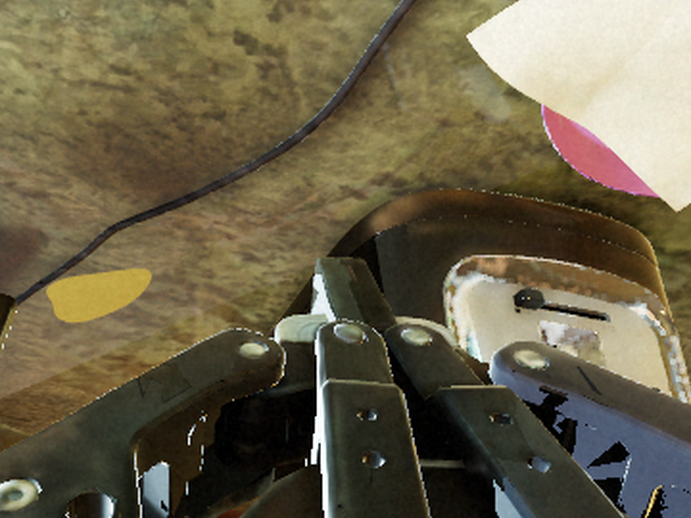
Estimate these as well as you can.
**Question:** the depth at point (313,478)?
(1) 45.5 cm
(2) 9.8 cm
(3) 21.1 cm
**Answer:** (2)

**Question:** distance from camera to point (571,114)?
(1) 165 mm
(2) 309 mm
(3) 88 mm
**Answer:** (2)

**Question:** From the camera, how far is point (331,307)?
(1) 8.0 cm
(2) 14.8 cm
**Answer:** (2)

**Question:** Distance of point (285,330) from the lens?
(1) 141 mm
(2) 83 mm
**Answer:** (1)

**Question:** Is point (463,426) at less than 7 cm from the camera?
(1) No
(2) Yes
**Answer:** (1)

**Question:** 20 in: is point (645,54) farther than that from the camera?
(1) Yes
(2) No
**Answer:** (2)

